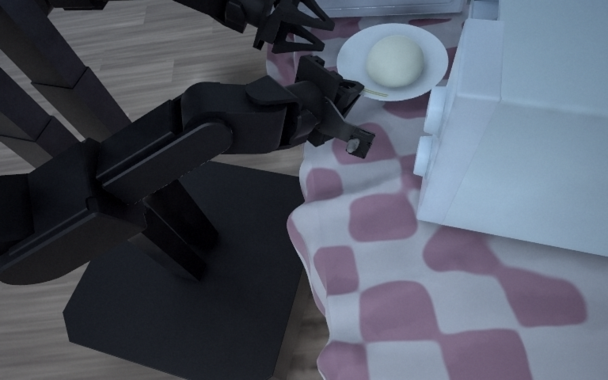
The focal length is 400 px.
### what depth is the steamed bun located at <405, 66> at
A rough figure will do.
54cm.

### Tell me the distance between the camera and pixel <73, 169>. A rough figure will do.
42cm.

### How far back from the lens is pixel <29, 298>? A rough figure will do.
137cm.

### Which one is farther, camera-wise: pixel <62, 150> or pixel <564, 24>?
Pixel <62, 150>.

### Find the distance between pixel <429, 229> and the camera. A rough figure will do.
53cm.

### For this image, determine the depth of pixel <152, 19>. A rough figure will do.
206cm.

